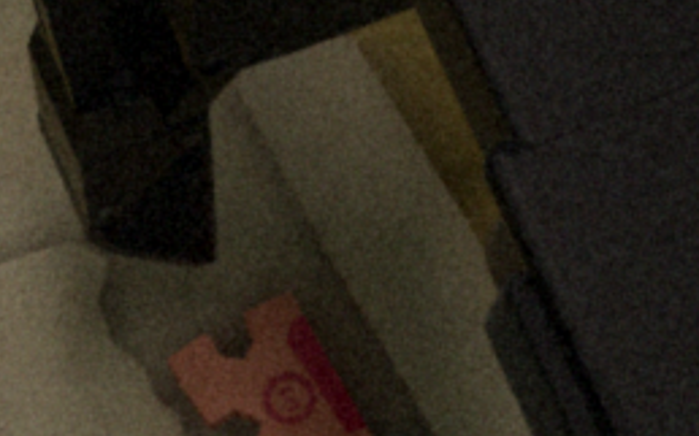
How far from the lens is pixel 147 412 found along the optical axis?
54.6 centimetres

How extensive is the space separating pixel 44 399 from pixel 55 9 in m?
0.164

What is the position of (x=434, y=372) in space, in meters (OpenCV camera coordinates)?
(0.018, 0.032, 0.550)

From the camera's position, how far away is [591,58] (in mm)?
316

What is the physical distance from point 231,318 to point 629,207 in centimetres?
25.2

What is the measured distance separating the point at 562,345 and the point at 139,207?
17.7cm

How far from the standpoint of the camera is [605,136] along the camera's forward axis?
313 millimetres

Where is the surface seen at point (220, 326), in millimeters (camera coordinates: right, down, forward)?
(-27, 23, 555)

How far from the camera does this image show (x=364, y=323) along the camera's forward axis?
21.89 inches

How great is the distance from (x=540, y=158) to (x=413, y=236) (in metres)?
0.247

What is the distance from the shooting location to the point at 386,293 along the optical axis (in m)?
0.555

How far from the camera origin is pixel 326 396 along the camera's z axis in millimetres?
544

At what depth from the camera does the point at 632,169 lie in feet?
1.026

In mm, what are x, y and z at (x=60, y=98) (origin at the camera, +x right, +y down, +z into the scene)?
(-49, -20, 445)

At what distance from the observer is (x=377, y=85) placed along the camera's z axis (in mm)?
567

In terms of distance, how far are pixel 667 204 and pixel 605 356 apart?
20 millimetres

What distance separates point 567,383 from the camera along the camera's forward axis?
0.307 metres
